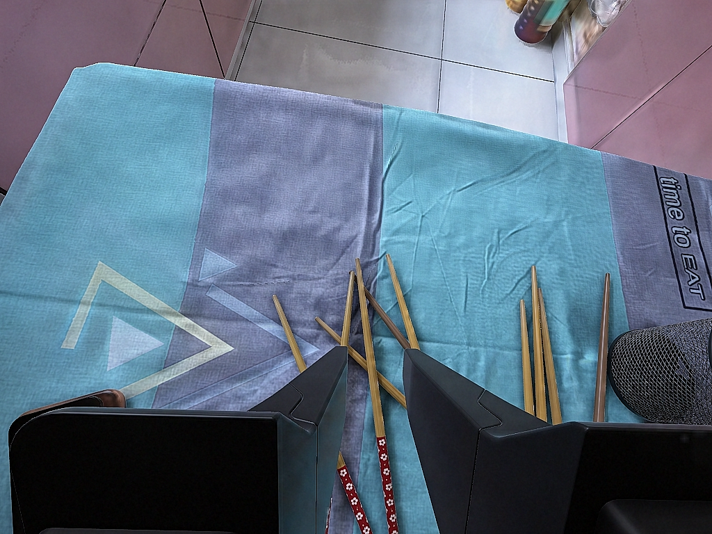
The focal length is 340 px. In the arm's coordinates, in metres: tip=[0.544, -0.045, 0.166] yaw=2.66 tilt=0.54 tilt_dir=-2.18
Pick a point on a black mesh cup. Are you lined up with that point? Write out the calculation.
Black mesh cup: at (636, 358)
Where the gripper would land: (341, 371)
Error right in the picture ≈ 0.289 m
Error up in the picture ≈ 0.020 m
Picture right, in the arm's axes = (cos(yaw), sin(yaw)) = (cos(2.66), sin(2.66)) = (-0.886, 0.463)
Picture up, in the arm's axes = (-sin(yaw), cos(yaw)) = (-0.463, -0.886)
Move = error right · picture right + error up · picture up = 0.289 · (-0.886, 0.463) + 0.020 · (-0.463, -0.886) = (-0.265, 0.116) m
Target = tip + move = (0.544, -0.045) + (-0.265, 0.116) = (0.279, 0.071) m
Distance to move = √((-0.265)² + 0.116²) = 0.289 m
Lined up (within 0.02 m)? 0.289 ≥ 0.02, so no
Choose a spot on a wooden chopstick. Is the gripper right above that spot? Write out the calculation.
Wooden chopstick: at (386, 487)
Where the gripper would land: (341, 371)
Error right in the picture ≈ 0.040 m
Error up in the picture ≈ -0.087 m
Picture right, in the arm's axes = (cos(yaw), sin(yaw)) = (cos(2.66), sin(2.66)) = (-0.886, 0.463)
Picture up, in the arm's axes = (-sin(yaw), cos(yaw)) = (-0.463, -0.886)
Move = error right · picture right + error up · picture up = 0.040 · (-0.886, 0.463) + (-0.087) · (-0.463, -0.886) = (0.005, 0.096) m
Target = tip + move = (0.544, -0.045) + (0.005, 0.096) = (0.549, 0.051) m
Distance to move = √(0.005² + 0.096²) = 0.096 m
Lined up (within 0.02 m)? 0.096 ≥ 0.02, so no
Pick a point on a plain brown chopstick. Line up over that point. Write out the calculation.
Plain brown chopstick: at (599, 402)
Where the gripper would land: (341, 371)
Error right in the picture ≈ 0.237 m
Error up in the picture ≈ -0.020 m
Picture right, in the arm's axes = (cos(yaw), sin(yaw)) = (cos(2.66), sin(2.66)) = (-0.886, 0.463)
Picture up, in the arm's axes = (-sin(yaw), cos(yaw)) = (-0.463, -0.886)
Move = error right · picture right + error up · picture up = 0.237 · (-0.886, 0.463) + (-0.020) · (-0.463, -0.886) = (-0.201, 0.127) m
Target = tip + move = (0.544, -0.045) + (-0.201, 0.127) = (0.343, 0.082) m
Distance to move = √((-0.201)² + 0.127²) = 0.238 m
Lined up already (within 0.02 m)? 0.238 ≥ 0.02, so no
